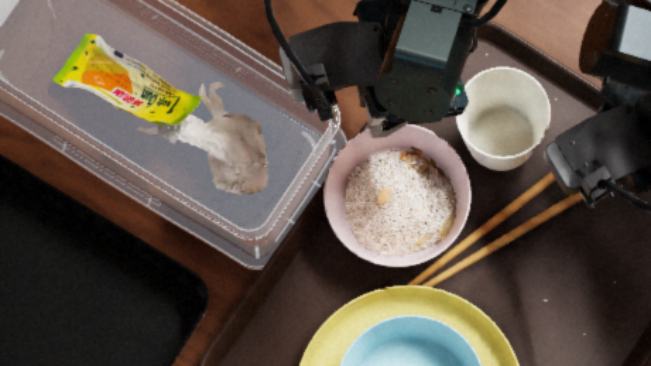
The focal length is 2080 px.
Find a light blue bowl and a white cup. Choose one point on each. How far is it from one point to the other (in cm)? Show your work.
Light blue bowl: at (408, 365), depth: about 168.5 cm
White cup: at (511, 134), depth: about 173.4 cm
Gap across the image: about 20.6 cm
Depth gap = 173.4 - 168.5 = 4.9 cm
Straight-line distance = sqrt(gap across the image^2 + depth gap^2) = sqrt(20.6^2 + 4.9^2) = 21.2 cm
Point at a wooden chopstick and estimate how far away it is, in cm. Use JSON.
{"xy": [511, 236], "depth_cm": 170.8}
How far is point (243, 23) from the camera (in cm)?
177.5
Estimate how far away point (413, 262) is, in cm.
168.0
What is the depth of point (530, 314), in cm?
169.7
